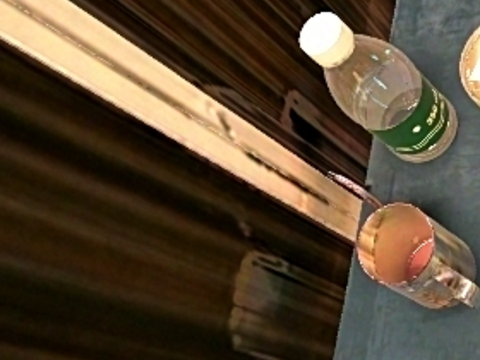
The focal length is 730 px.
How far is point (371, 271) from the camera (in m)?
0.500
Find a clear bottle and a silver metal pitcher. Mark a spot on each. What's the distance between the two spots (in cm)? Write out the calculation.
Clear bottle: pixel (374, 91), depth ≈ 50.1 cm
Silver metal pitcher: pixel (386, 242), depth ≈ 53.2 cm
Difference across the image ≈ 11.1 cm
Depth difference = 53.2 - 50.1 = 3.1 cm
Straight-line distance = √(difference across the image² + depth difference²) = √(11.1² + 3.1²) = 11.5 cm
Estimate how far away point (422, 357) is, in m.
0.524
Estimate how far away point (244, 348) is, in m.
0.618
